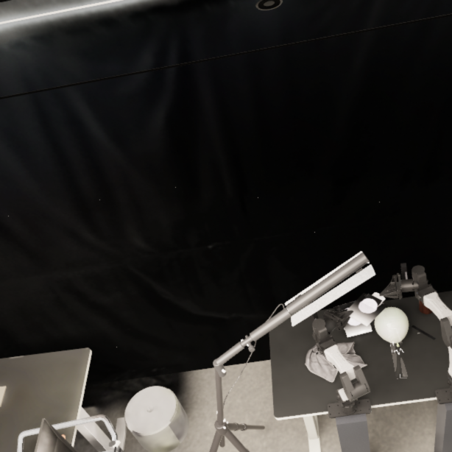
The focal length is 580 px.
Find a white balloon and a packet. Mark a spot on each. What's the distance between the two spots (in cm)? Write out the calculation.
White balloon: at (387, 320), depth ≈ 278.8 cm
Packet: at (366, 315), depth ≈ 259.3 cm
Difference in the image plane ≈ 13.3 cm
Depth difference = 278.8 − 259.3 = 19.5 cm
Total distance = √(difference in the image plane² + depth difference²) = √(13.3² + 19.5²) = 23.6 cm
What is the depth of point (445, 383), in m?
2.69
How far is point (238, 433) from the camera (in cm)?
360.6
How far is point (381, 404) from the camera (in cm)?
268.2
